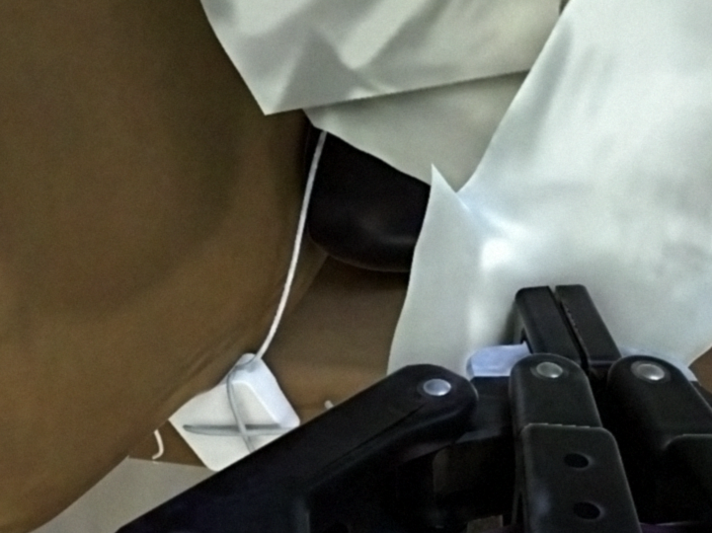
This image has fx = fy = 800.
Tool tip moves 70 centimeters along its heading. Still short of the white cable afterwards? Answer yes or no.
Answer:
No
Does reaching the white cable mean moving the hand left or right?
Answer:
Left
